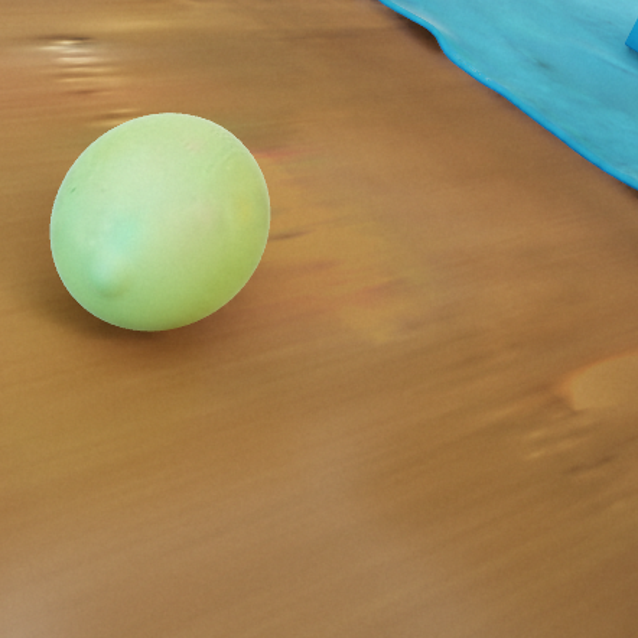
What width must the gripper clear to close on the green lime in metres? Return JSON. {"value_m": 0.047}
